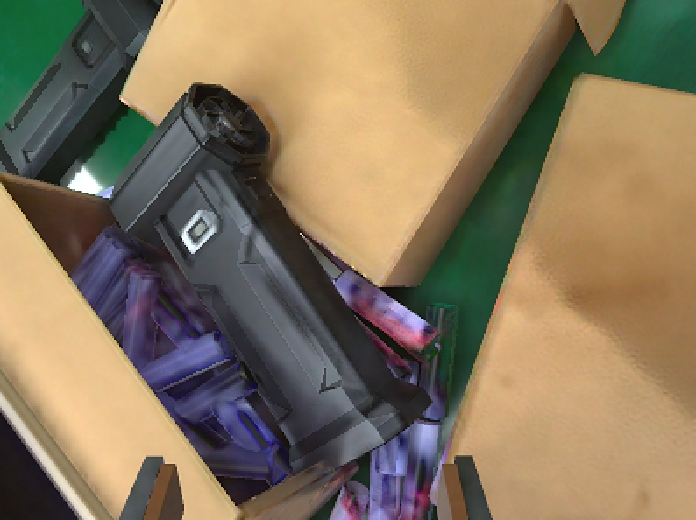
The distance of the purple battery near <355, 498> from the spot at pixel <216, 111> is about 0.182m.
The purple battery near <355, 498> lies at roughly 0.275m from the camera.
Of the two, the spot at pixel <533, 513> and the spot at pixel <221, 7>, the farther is the spot at pixel <221, 7>.
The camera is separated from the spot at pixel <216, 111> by 0.239m.
